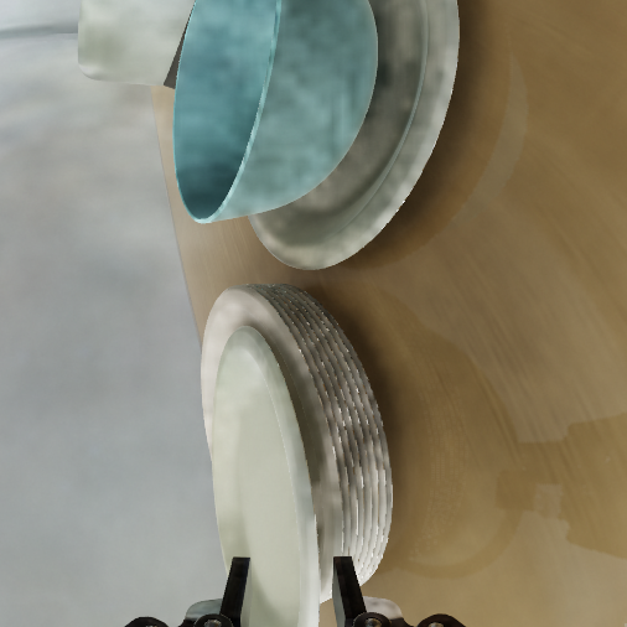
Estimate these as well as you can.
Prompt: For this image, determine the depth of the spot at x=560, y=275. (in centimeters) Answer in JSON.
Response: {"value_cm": 10.9}

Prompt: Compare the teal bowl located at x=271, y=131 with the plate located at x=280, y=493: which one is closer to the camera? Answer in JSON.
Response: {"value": "teal bowl"}

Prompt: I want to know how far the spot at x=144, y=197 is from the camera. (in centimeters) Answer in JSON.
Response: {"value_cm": 69.7}

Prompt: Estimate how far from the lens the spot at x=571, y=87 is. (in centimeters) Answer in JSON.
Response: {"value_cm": 9.3}

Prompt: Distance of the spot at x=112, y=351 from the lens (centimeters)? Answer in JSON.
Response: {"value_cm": 49.1}

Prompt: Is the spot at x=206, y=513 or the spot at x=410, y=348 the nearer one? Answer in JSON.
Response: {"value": "spot at x=410, y=348"}

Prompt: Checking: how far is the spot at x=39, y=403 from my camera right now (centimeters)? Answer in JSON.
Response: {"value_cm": 40.2}

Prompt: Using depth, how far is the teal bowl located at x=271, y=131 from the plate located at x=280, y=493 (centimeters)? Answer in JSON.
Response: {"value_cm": 17.9}

